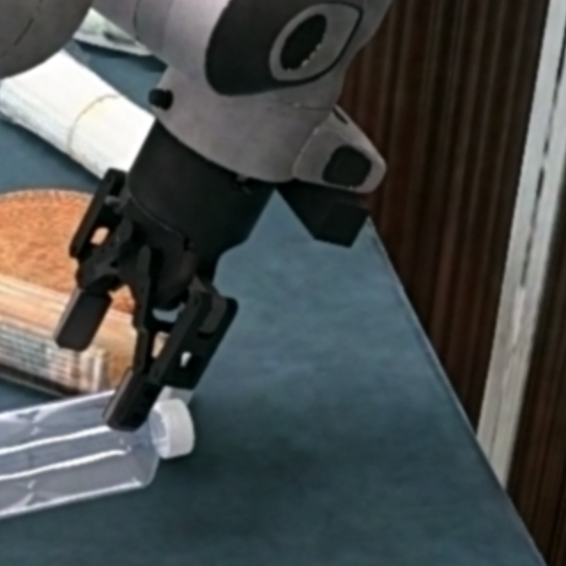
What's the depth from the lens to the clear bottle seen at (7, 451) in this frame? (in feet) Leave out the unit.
5.0

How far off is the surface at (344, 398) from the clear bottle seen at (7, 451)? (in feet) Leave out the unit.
0.8

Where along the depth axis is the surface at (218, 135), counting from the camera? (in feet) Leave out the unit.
4.7

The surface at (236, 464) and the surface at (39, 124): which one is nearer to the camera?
surface at (236, 464)

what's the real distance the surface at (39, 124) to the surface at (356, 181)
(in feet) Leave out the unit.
1.3

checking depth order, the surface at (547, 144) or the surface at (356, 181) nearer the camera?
surface at (356, 181)

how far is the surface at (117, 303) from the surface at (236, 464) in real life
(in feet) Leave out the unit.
0.5

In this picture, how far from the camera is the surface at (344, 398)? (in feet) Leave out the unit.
5.4

